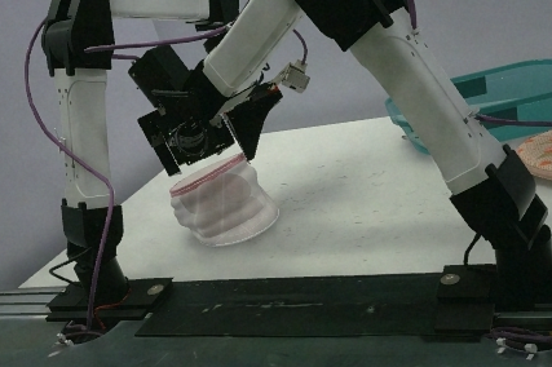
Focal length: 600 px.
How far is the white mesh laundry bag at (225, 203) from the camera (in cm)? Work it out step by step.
True size ≈ 15.7 cm
Edges: (181, 226), (261, 186)
Size in the image = √((261 - 181)² + (226 - 186)²) = 89 px
Depth = focal length · true size / size in the image = 600 · 15.7 / 89 = 105.8 cm
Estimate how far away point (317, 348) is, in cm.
71.0
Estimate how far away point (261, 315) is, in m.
0.797
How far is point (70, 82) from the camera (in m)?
0.813
